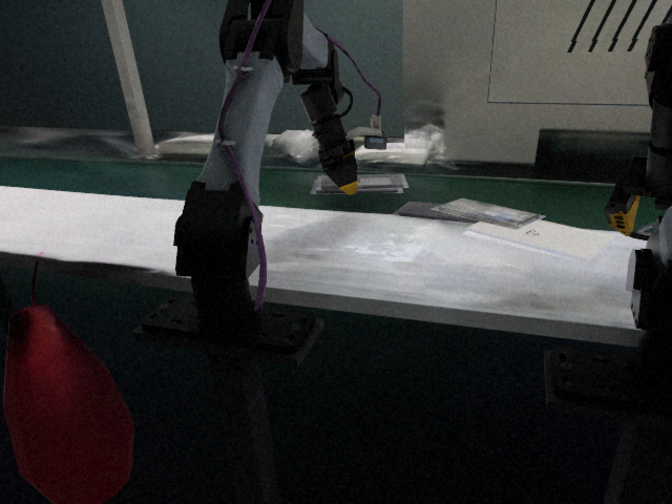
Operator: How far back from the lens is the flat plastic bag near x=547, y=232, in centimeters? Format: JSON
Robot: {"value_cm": 76.4}
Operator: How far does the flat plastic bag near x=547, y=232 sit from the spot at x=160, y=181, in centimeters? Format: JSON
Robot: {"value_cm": 89.0}
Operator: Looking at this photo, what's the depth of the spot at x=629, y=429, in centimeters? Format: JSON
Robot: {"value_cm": 46.8}
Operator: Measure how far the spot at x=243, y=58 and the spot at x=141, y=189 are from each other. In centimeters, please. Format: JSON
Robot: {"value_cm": 64.0}
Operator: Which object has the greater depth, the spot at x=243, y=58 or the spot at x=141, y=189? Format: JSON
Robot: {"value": "spot at x=141, y=189"}
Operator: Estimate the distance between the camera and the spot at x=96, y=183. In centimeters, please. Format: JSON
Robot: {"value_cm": 121.3}
